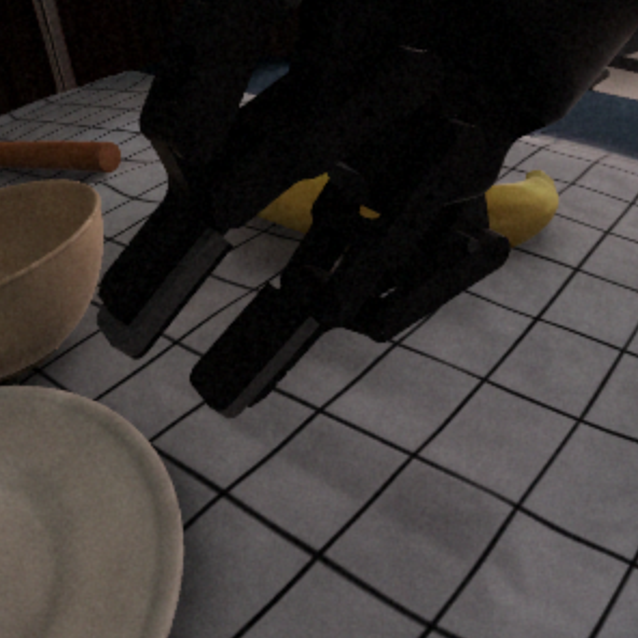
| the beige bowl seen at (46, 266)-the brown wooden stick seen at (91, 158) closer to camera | the beige bowl |
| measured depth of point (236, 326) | 7.5 inches |
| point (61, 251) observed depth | 8.9 inches |
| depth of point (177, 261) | 6.1 inches |
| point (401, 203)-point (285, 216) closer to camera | point (401, 203) |
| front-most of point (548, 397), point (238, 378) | point (238, 378) |
